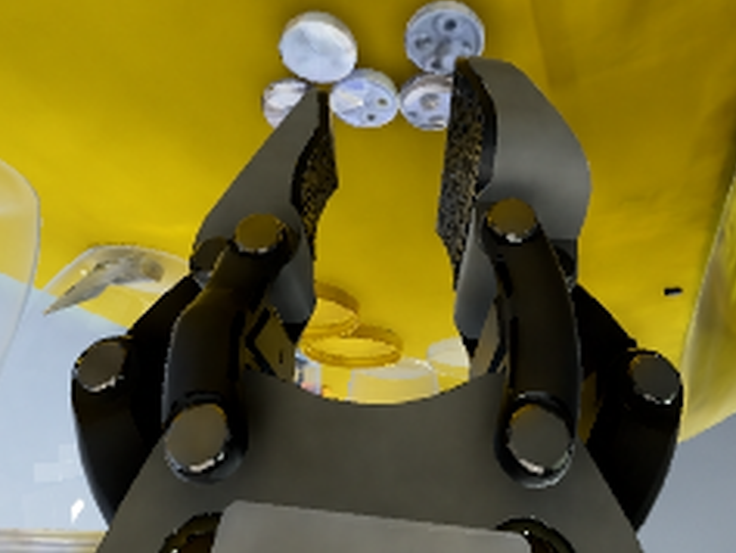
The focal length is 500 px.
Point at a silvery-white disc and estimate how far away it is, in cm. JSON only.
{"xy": [461, 26], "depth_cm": 15.8}
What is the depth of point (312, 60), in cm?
17.0
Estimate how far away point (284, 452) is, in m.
0.068
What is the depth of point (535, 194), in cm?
8.8
